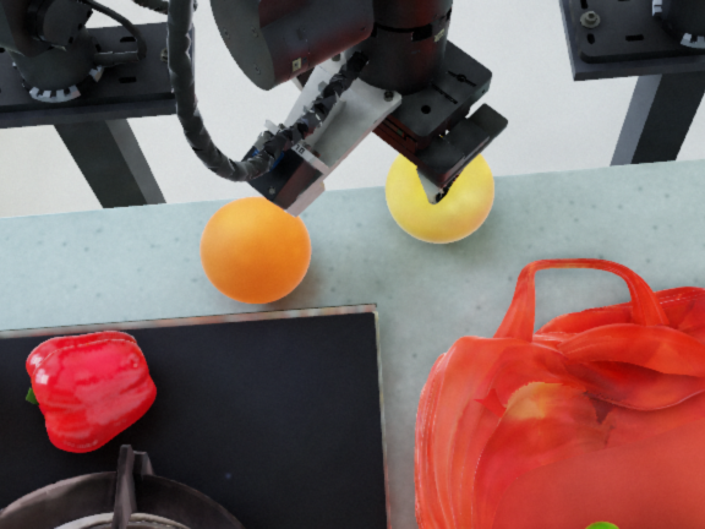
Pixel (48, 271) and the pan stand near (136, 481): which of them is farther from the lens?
pixel (48, 271)

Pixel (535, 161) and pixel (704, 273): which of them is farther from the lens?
pixel (535, 161)

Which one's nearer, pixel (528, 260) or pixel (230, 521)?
pixel (230, 521)

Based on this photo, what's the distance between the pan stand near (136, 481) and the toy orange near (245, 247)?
17.0 cm

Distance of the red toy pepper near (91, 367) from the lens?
69.0 cm

